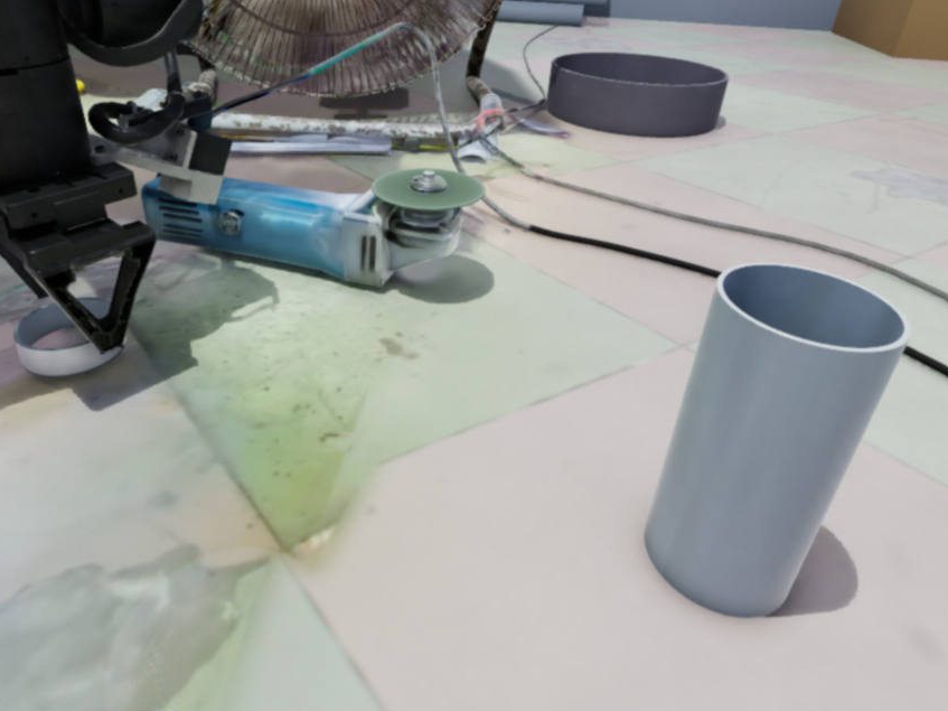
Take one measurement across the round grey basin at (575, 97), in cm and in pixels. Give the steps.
Physical size: about 23.8 cm
Opposite edges: (548, 85), (721, 104)
Size in the image = sqrt((721 - 548)^2 + (104 - 85)^2) = 174 px
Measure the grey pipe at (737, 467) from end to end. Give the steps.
Physical size: about 14.3 cm
Opposite edges: (678, 592), (830, 273)
Size in the image = sqrt((830 - 678)^2 + (592 - 273)^2) = 353 px
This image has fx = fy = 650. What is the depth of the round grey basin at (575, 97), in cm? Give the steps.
Distance = focal length * physical size / size in the image = 650 * 23.8 / 174 = 88.9 cm
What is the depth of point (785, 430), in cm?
21.9
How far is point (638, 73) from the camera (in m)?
1.071
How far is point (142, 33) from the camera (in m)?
0.350
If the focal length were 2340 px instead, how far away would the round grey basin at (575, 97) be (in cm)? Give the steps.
Distance = focal length * physical size / size in the image = 2340 * 23.8 / 174 = 320.1 cm
